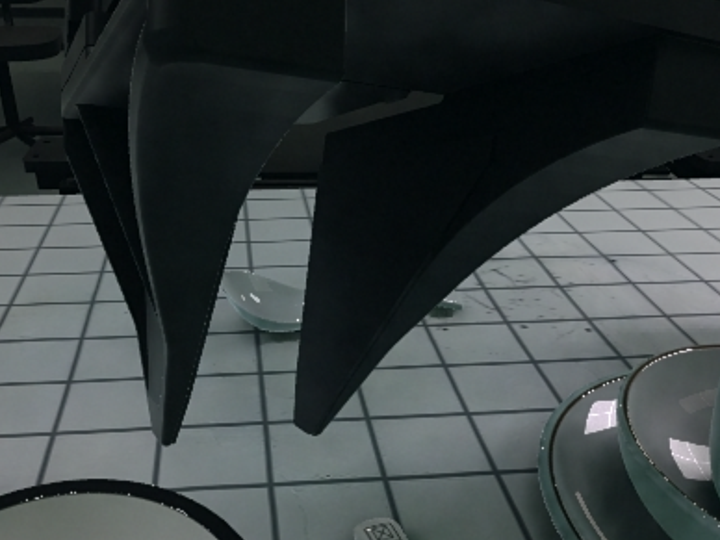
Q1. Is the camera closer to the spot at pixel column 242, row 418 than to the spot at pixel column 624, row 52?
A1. Nope.

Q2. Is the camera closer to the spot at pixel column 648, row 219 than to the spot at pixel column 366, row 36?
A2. Nope.

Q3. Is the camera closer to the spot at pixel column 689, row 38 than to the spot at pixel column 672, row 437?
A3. Yep.

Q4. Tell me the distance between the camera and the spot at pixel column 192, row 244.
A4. 11.4 cm.

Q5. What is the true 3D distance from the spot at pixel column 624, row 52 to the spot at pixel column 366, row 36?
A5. 3.5 cm.

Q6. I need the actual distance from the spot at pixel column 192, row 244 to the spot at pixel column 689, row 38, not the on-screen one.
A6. 7.7 cm.

